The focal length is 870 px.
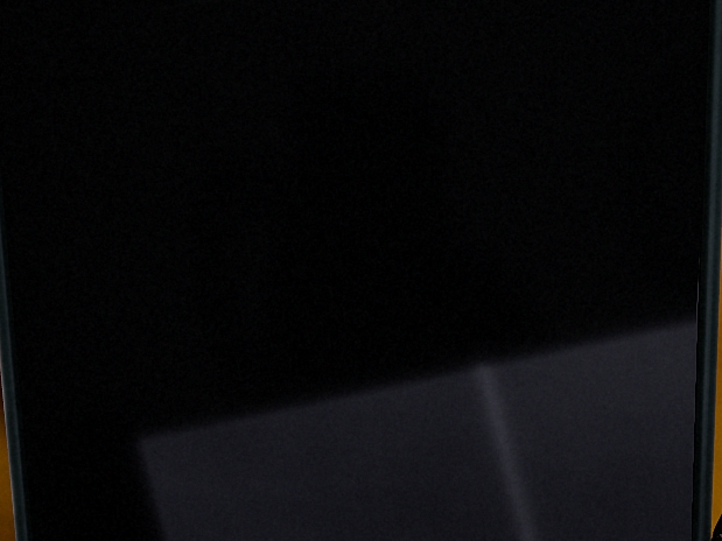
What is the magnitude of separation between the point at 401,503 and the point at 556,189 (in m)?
0.038

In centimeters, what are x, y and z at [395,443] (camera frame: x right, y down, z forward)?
(0.4, 1.9, 9.5)

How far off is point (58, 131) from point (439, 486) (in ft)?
0.183

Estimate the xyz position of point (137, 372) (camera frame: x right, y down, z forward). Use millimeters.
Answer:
(-24, 11, 93)

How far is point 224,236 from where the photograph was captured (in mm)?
91

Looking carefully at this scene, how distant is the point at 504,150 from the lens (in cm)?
9.0

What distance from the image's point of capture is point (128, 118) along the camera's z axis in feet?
0.292

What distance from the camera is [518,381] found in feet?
0.307

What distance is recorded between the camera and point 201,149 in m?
0.090

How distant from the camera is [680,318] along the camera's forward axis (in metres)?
0.093

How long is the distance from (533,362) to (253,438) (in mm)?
31

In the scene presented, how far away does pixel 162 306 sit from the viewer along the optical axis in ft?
0.302

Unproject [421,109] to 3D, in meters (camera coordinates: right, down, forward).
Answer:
(0.006, -0.017, 0.089)

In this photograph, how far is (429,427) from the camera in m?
0.094

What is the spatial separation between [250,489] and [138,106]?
4.3cm

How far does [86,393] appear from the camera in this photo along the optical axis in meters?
0.093
